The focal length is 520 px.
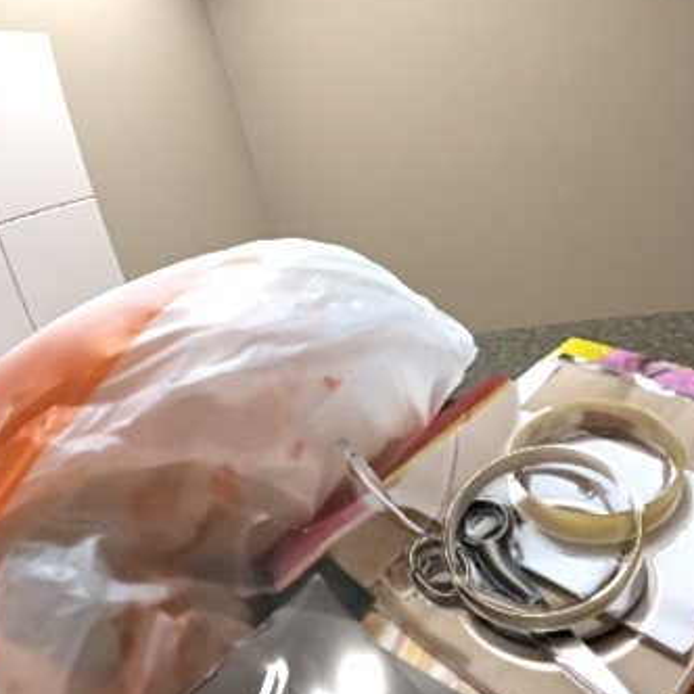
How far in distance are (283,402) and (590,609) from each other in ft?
0.54

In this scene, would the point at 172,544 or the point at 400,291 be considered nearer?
the point at 172,544

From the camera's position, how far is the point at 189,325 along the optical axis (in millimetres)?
244

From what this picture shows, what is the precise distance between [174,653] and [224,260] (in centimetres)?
20.7

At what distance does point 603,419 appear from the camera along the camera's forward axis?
0.935 ft

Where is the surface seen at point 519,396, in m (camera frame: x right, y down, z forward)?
(0.117, 0.031, 0.341)

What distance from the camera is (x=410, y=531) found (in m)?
0.26

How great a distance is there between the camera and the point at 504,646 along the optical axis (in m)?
0.18

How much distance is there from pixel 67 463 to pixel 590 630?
0.23m

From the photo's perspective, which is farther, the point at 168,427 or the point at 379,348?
the point at 379,348

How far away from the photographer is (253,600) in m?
0.24

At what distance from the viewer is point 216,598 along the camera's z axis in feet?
0.70

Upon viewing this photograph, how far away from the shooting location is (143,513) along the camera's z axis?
8.14 inches

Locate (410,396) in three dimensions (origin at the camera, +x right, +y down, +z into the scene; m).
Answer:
(0.038, 0.029, 0.311)

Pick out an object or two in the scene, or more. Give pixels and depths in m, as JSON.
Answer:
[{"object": "yellowish tape ring", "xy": [525, 437], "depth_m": 0.285}]

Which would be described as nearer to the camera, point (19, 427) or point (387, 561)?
point (19, 427)

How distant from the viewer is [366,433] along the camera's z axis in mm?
288

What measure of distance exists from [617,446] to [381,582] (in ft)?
0.51
